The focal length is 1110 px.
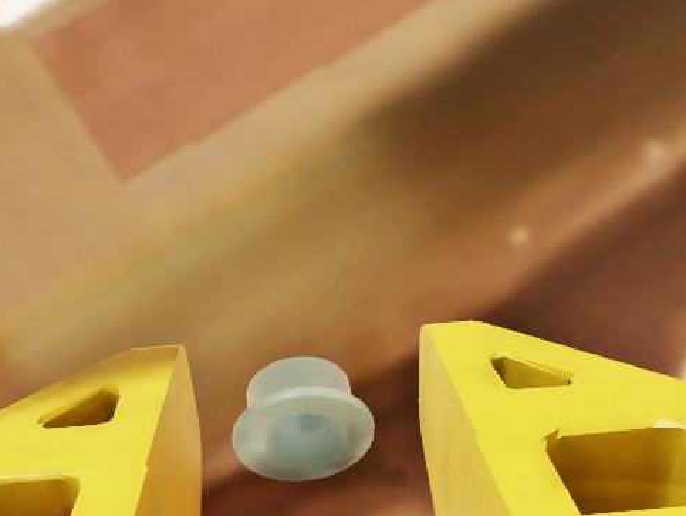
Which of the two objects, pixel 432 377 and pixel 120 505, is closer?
pixel 120 505

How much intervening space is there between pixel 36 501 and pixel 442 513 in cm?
3.6

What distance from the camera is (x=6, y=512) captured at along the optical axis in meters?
0.076

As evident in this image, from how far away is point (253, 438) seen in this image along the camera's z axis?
10.0 centimetres

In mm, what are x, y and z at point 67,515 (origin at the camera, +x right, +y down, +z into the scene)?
(-19, 18, 76)

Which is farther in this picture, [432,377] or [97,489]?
[432,377]

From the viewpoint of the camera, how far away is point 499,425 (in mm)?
76

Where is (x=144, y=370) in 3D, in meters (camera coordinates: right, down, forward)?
(-0.016, 0.009, 0.087)

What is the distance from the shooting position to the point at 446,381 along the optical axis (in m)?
0.085

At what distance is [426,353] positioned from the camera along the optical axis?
93mm

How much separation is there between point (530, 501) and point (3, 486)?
35 mm

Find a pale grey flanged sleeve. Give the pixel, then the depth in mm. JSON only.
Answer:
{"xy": [273, 431], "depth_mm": 105}

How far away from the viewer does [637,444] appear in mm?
76

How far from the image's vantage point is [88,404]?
0.084 meters

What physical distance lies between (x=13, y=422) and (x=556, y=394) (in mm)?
39

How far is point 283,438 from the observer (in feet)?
0.344
